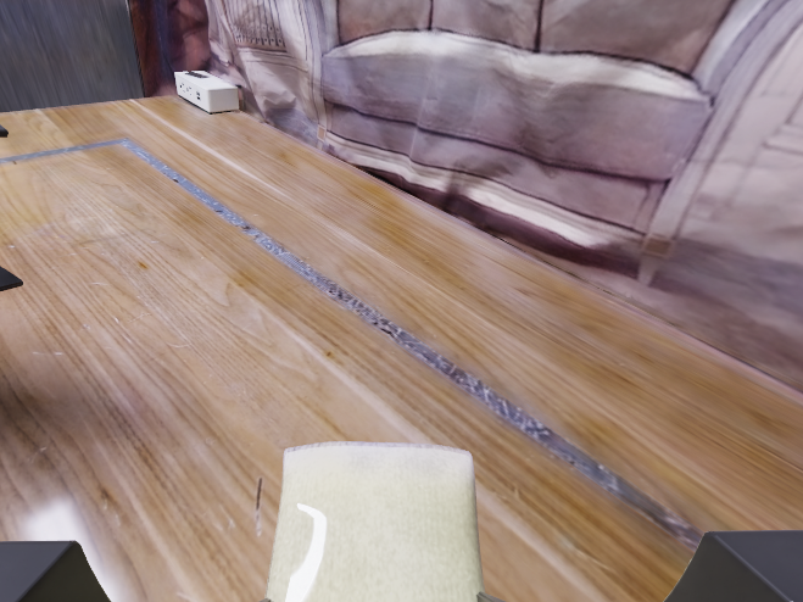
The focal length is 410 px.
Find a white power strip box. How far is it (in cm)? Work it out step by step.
Position in the image: (213, 93)
Edge pixels: (175, 76), (238, 108)
Apparent size = √((238 - 175)² + (108 - 76)²) = 71 px
Physical size ≈ 15.2 cm
Distance from the camera = focal length · physical size / apparent size = 410 · 15.2 / 71 = 87.8 cm
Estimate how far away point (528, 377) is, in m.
0.387
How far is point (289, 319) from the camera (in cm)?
41.0
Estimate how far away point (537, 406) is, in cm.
36.2
